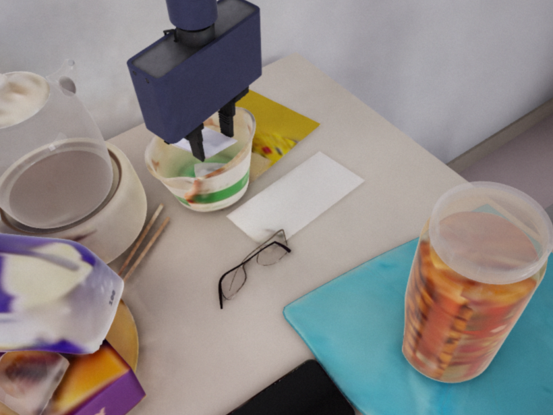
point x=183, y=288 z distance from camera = 23.9 in.
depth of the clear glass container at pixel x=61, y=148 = 19.9 in.
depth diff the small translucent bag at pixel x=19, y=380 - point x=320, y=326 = -5.0 in.
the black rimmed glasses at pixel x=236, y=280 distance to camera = 23.7 in.
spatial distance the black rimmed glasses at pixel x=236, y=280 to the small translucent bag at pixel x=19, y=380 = 9.9 in.
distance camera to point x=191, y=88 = 19.6 in.
